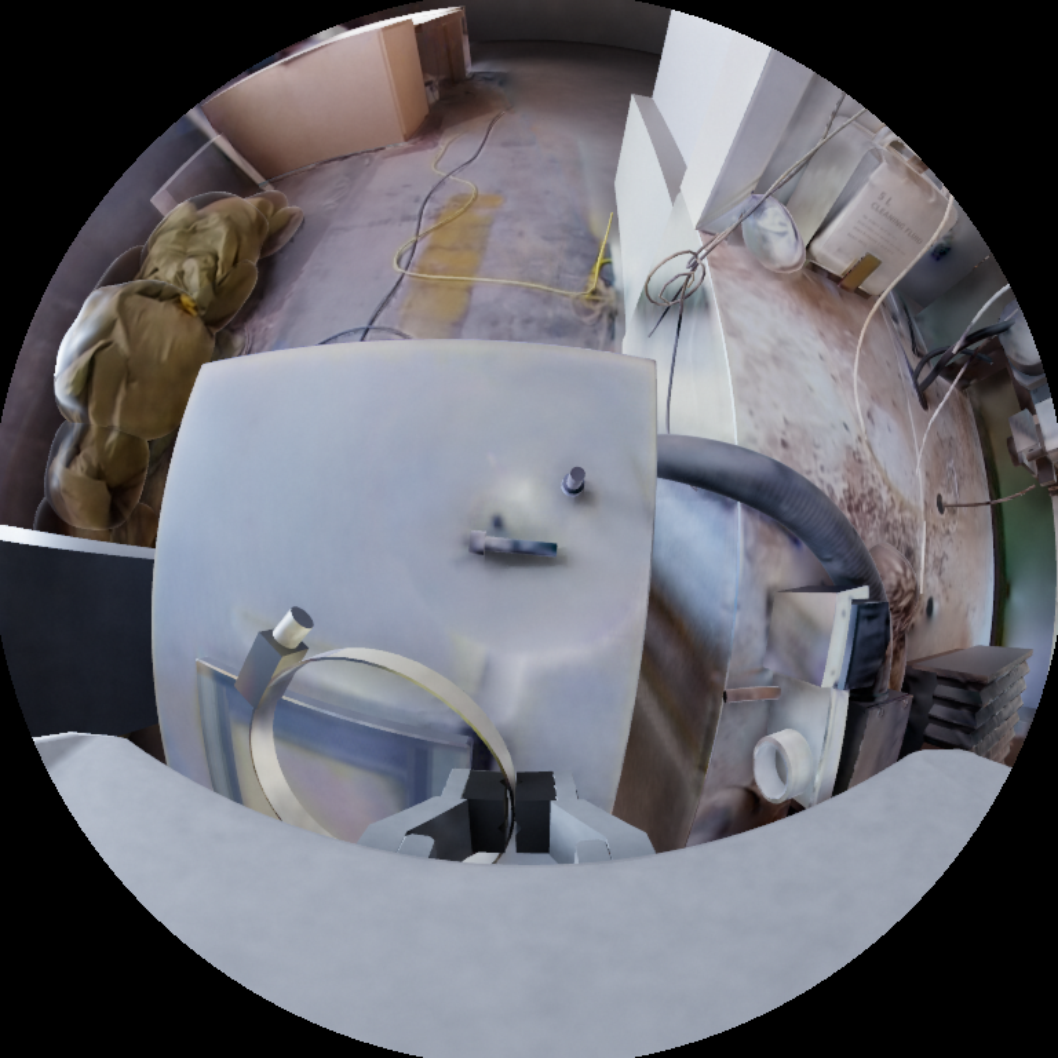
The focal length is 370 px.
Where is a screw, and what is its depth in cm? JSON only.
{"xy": [540, 547], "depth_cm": 12.7}
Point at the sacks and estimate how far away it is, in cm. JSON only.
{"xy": [137, 396], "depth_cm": 69.1}
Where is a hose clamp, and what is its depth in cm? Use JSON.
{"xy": [283, 656], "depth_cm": 7.8}
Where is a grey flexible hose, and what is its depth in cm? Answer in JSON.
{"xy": [743, 478], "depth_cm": 28.8}
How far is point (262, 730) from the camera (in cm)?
8.1
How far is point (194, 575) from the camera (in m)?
0.132
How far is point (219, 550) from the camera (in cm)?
13.4
